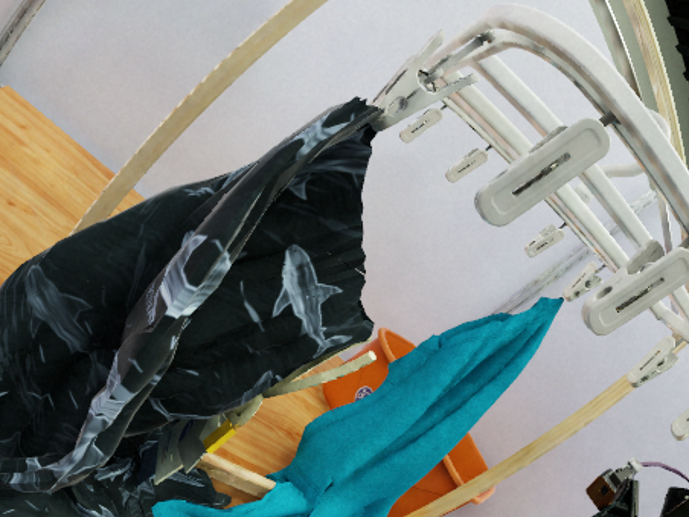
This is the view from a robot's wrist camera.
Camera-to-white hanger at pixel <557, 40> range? approximately 5.3 in
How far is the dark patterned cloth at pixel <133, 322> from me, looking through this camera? approximately 7.5 in
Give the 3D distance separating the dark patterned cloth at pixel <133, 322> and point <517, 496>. approximately 34.8 in
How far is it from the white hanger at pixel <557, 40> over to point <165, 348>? approximately 7.5 in
